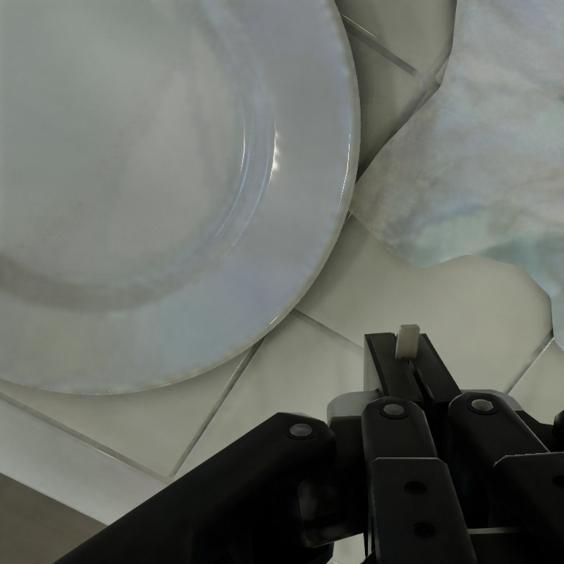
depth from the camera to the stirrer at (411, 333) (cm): 14.6
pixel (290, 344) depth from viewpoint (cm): 29.5
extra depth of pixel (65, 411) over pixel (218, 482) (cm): 19.9
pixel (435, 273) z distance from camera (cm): 28.7
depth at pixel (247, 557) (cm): 10.4
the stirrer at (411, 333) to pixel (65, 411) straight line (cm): 20.7
